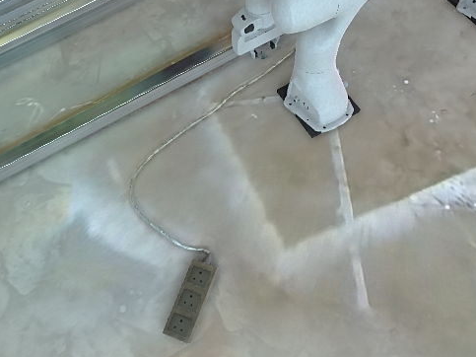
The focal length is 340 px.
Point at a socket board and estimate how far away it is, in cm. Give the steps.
Pixel: (182, 307)
Endpoints: (175, 339), (210, 252)
Apparent size = sqrt((210 - 175)^2 + (339 - 252)^2) = 94 px
True size: about 23.7 cm
Depth = focal length * true size / apparent size = 340 * 23.7 / 94 = 85.7 cm
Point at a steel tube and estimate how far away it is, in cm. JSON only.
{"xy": [113, 8], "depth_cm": 126.0}
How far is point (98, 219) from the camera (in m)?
1.013
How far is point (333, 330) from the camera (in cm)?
84.5
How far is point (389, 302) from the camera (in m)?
0.851
